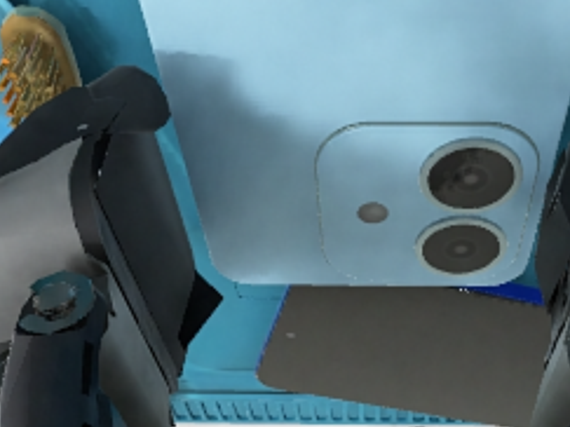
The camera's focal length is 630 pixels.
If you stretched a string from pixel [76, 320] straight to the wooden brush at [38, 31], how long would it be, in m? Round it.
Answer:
0.06 m
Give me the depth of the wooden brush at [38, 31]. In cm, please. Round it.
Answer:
12 cm
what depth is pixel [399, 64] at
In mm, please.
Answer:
108 mm
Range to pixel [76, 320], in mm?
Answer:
81 mm
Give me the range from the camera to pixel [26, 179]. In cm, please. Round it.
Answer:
9 cm
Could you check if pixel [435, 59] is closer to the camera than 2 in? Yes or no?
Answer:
No
